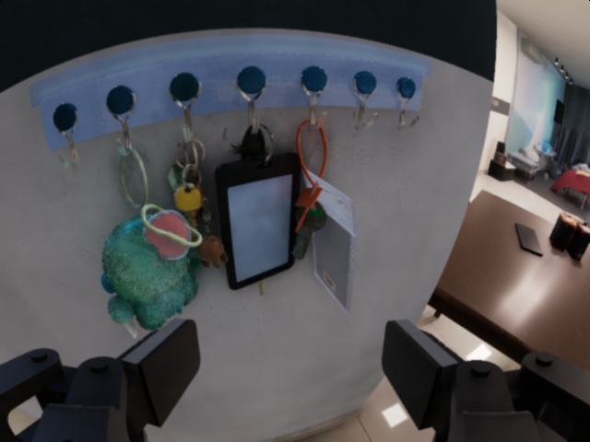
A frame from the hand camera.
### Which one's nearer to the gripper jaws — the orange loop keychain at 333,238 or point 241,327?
the orange loop keychain at 333,238

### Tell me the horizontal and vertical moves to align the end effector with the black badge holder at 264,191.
left: 0.021 metres and up: 0.067 metres

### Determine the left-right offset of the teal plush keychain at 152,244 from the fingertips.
left: 0.085 metres

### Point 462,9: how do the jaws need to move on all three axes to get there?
right: 0.179 metres, up: 0.271 metres and forward: 0.074 metres

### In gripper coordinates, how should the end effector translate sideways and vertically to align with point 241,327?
left: 0.059 metres and down: 0.075 metres

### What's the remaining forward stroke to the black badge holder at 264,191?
0.097 metres

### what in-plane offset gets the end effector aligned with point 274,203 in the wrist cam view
left: 0.014 metres and up: 0.059 metres

